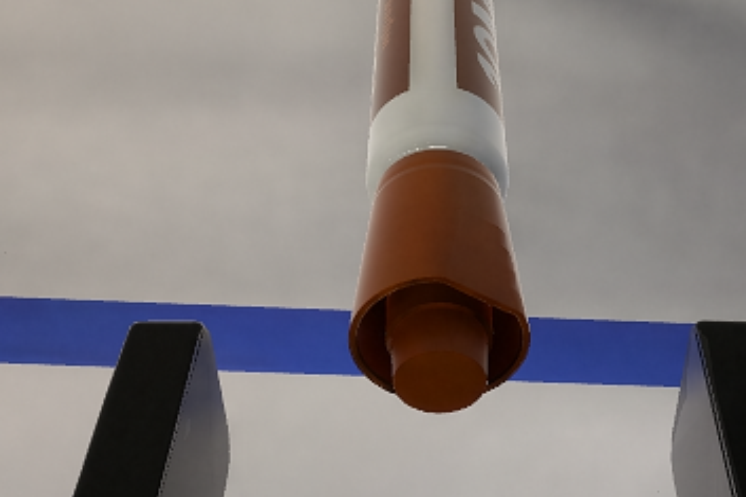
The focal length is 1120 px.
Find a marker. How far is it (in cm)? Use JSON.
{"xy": [436, 91], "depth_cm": 13.6}
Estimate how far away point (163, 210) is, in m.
0.255
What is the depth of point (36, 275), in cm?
26.6
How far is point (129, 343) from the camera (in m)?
0.105
